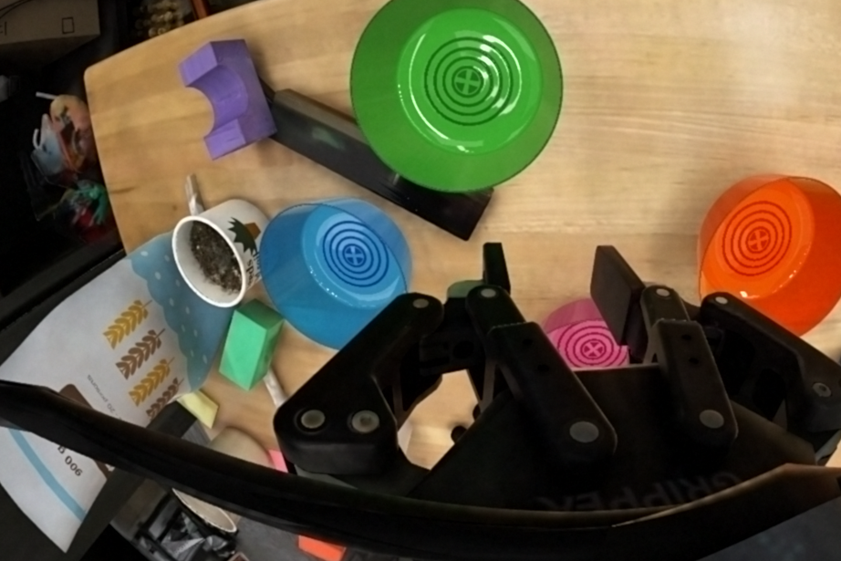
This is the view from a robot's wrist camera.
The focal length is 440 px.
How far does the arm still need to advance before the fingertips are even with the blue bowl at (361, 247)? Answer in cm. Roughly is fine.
The blue bowl at (361, 247): 16 cm.

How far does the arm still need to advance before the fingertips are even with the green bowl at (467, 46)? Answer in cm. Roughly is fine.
The green bowl at (467, 46): 13 cm.

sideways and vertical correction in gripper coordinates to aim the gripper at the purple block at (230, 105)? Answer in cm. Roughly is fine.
In gripper coordinates, pointing the fingers straight at the purple block at (230, 105) calls for a shift of 20 cm to the left and 5 cm up.

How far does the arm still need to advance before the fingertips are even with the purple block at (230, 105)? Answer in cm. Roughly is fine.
The purple block at (230, 105): 14 cm.

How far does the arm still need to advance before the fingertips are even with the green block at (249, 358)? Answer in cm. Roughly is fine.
The green block at (249, 358): 14 cm.

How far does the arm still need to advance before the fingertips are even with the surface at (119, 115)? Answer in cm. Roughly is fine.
The surface at (119, 115): 21 cm.

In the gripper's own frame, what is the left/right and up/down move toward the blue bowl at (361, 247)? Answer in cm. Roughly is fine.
You'd move 11 cm to the left and 6 cm down.

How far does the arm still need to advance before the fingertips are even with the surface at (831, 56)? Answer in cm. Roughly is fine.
The surface at (831, 56): 8 cm.

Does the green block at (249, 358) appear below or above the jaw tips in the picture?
The green block at (249, 358) appears below the jaw tips in the picture.

